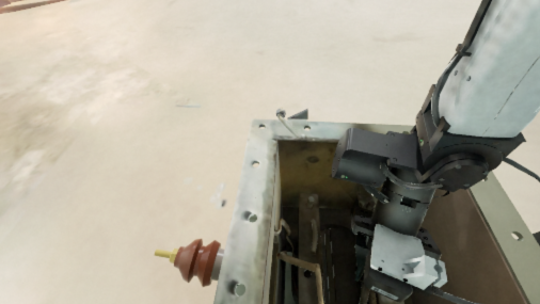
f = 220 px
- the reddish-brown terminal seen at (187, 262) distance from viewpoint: 312mm
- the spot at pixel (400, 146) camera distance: 254mm
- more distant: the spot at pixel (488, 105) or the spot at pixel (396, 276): The spot at pixel (396, 276)
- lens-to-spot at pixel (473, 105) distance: 164mm
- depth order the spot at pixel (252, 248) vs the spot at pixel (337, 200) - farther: The spot at pixel (337, 200)
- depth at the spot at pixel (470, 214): 282mm
